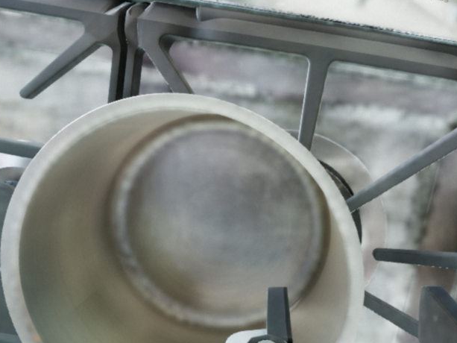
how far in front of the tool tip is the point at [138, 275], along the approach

The approach depth from the fingertips to the point at [138, 275] is about 0.150 meters.

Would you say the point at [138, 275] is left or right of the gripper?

Aligning the TCP with the point at [138, 275] requires a shift to the left.

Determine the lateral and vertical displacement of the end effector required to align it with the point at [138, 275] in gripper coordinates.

In the gripper's own frame, pointing the fingers straight at the point at [138, 275] calls for a shift of 0.119 meters left and 0.048 meters down.

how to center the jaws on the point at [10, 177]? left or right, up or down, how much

Lining the jaws up with the point at [10, 177] requires a translation of 0.248 meters left and 0.007 meters up.

